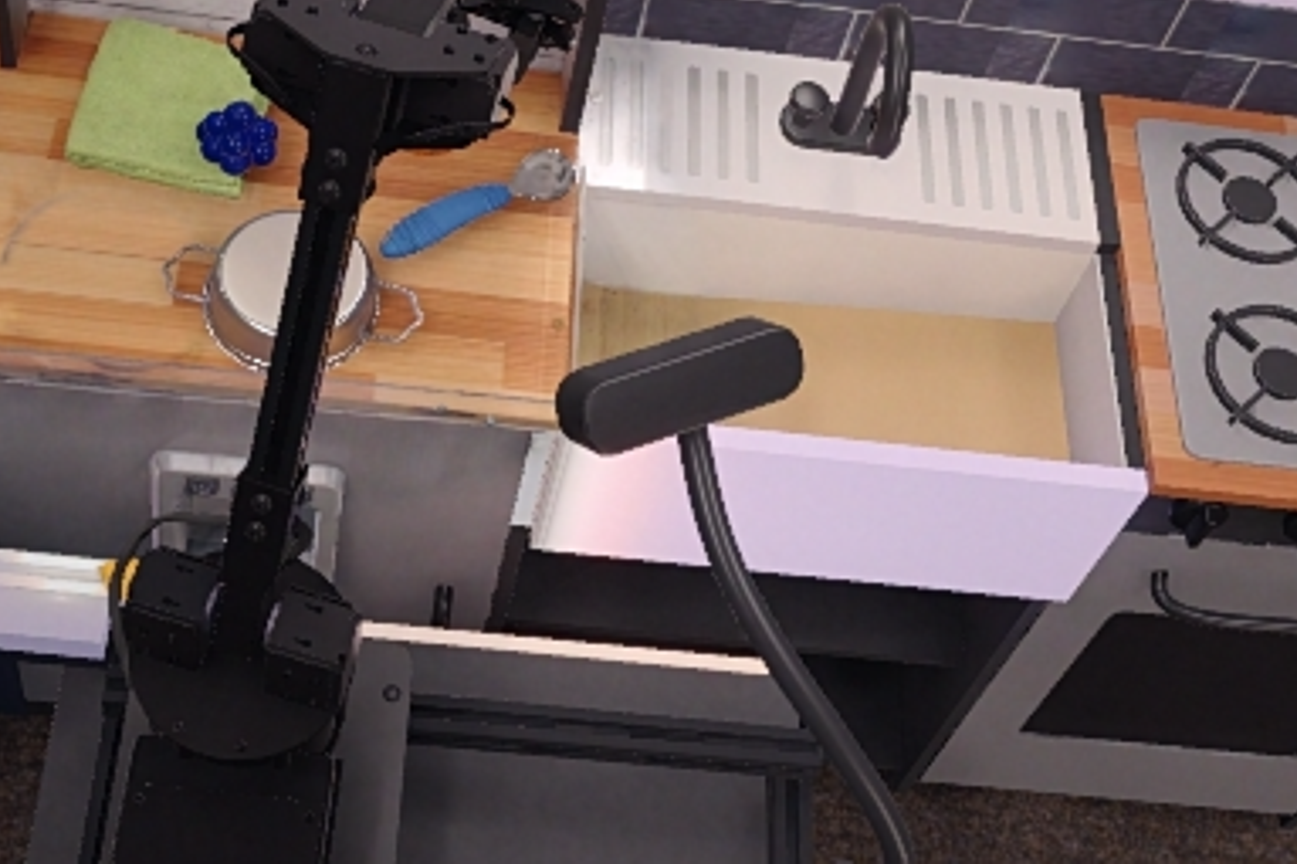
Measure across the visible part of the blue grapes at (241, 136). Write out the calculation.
Physical size: about 4.6 cm
Endpoints: (200, 152), (276, 123)
Size in the image = sqrt((276 - 200)^2 + (152 - 123)^2) = 81 px
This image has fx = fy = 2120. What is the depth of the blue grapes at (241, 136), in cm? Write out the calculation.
Distance = focal length * physical size / size in the image = 2120 * 4.6 / 81 = 120.4 cm
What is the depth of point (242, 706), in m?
0.916
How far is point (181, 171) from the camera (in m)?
1.198
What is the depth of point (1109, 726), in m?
1.499
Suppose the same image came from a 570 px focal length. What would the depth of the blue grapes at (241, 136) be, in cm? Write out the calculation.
Distance = focal length * physical size / size in the image = 570 * 4.6 / 81 = 32.4 cm
